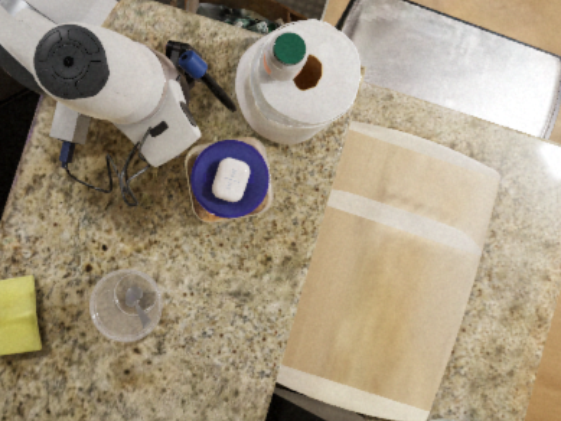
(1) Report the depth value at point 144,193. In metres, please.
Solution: 1.4m
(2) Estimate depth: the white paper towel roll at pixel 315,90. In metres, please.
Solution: 1.1m
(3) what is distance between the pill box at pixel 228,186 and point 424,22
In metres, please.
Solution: 0.8m
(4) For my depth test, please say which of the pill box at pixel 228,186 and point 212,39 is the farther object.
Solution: point 212,39
